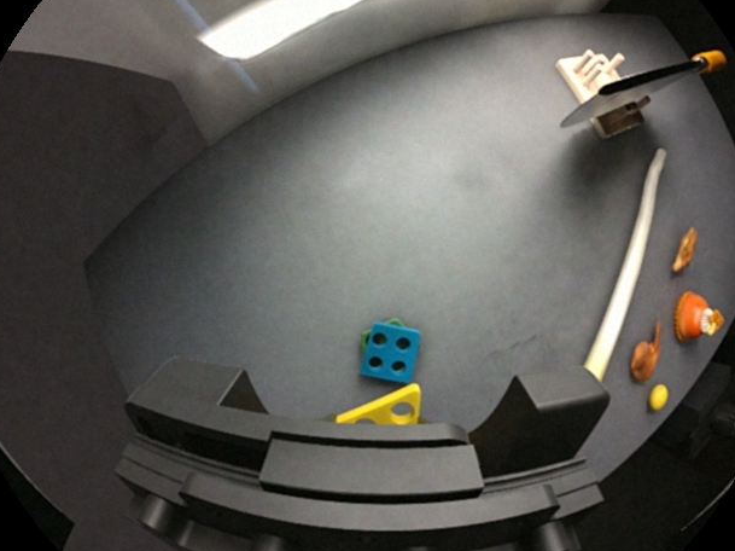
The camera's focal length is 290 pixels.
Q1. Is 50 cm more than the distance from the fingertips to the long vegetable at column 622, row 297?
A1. Yes

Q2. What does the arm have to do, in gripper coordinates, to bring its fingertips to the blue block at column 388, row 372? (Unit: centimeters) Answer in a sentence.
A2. The fingertips will meet the blue block at column 388, row 372 after a gripper-frame move of 1.0 cm to the right, 2.8 cm down and 7.5 cm forward.

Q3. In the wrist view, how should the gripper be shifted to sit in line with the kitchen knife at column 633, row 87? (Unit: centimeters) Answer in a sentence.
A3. Correction is 16.0 cm to the right and 19.8 cm up.

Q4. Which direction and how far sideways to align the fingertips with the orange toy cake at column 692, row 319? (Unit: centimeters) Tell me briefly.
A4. Should be 39.5 cm to the right.

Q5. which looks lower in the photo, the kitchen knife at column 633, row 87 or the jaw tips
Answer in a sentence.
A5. In the photo, the jaw tips appear lower than the kitchen knife at column 633, row 87.

